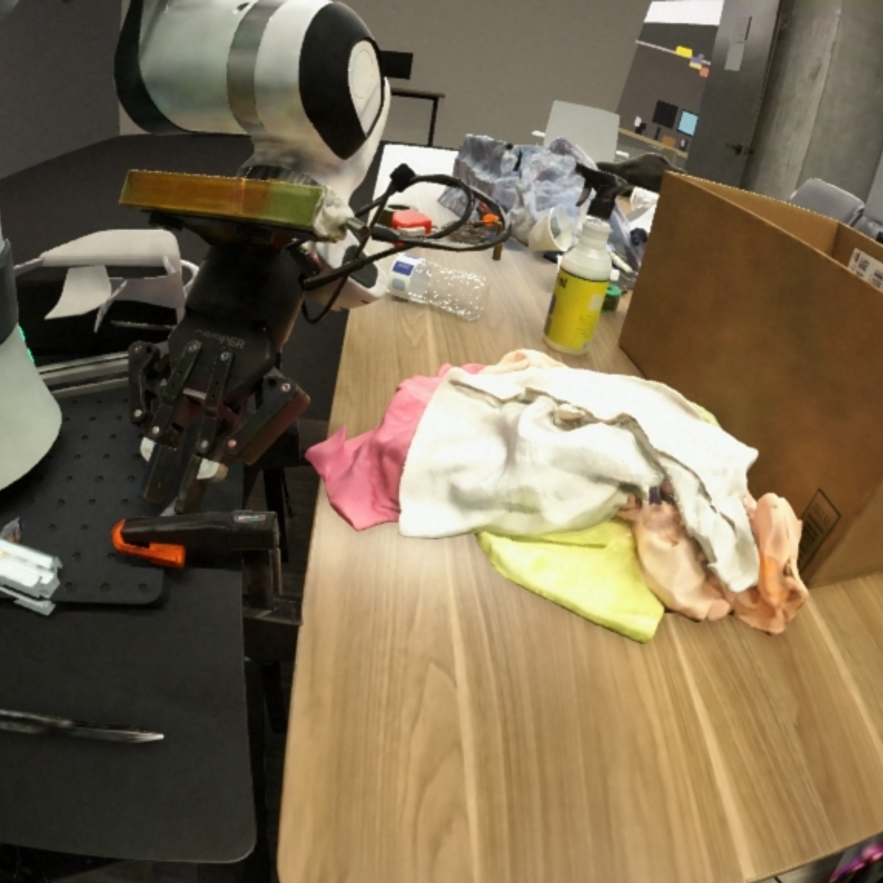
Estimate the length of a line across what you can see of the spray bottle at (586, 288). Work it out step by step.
Real size ≈ 6.5 cm
Endpoints: (556, 280), (605, 293)
Apparent size = √((605 − 556)² + (293 − 280)²) = 51 px
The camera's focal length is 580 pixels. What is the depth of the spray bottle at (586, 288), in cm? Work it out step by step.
Depth = focal length × real size / apparent size = 580 × 6.5 / 51 = 73.9 cm
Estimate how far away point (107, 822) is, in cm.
20.5
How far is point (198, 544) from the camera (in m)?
0.320
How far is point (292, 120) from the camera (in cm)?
29.9
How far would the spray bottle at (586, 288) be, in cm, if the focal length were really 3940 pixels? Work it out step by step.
Depth = focal length × real size / apparent size = 3940 × 6.5 / 51 = 502.2 cm
